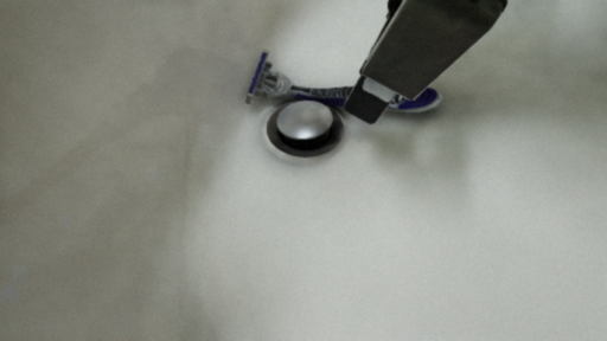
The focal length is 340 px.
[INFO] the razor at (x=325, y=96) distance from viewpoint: 0.23 m.
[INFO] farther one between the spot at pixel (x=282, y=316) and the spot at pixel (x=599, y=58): The spot at pixel (x=599, y=58).
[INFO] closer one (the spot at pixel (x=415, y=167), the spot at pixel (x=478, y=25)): The spot at pixel (x=478, y=25).
